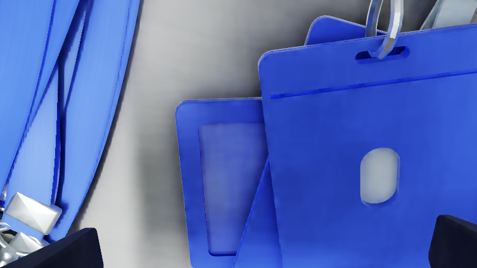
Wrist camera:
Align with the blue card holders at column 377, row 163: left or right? right
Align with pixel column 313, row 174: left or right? right
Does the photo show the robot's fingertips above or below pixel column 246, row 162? below
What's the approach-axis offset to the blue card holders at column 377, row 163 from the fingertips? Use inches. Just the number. 1.3
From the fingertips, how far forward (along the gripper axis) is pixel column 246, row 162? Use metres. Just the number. 0.047
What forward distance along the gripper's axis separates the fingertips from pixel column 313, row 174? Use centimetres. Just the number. 3.0
